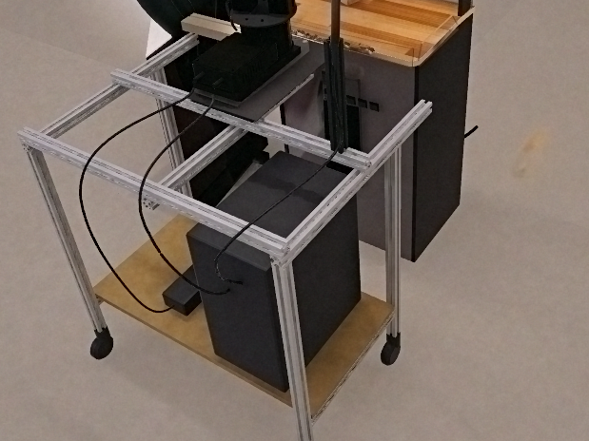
Input: Which is farther away in this picture, the spot at column 389, row 181 or the spot at column 185, row 251?
Output: The spot at column 185, row 251.
Input: Seen from the camera, which is farther off, the spot at column 303, row 168 or the spot at column 186, row 201?
Output: The spot at column 303, row 168.
Input: The spot at column 268, row 134 closer than the spot at column 170, row 148? Return a boolean.
Output: True
Input: What's the depth to the spot at column 302, row 312 in m?
Output: 1.23 m.
Input: Next, the distance between the spot at column 268, row 134 and the spot at column 302, row 312. [m]
Output: 0.29 m.
Input: Give me the direct distance from the spot at column 170, row 148 to the spot at column 389, row 181. [m]
Output: 0.53 m.
